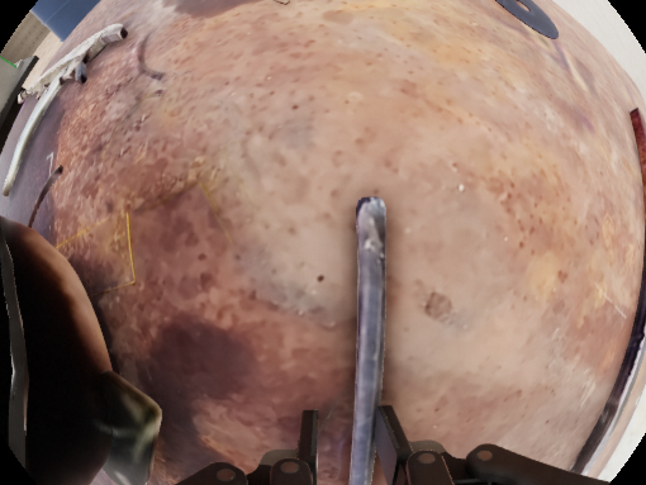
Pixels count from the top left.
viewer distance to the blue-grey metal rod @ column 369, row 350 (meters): 0.099
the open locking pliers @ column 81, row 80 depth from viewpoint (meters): 0.123
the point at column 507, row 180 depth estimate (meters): 0.119
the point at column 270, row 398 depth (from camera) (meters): 0.108
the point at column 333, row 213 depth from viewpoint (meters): 0.117
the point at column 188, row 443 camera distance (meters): 0.104
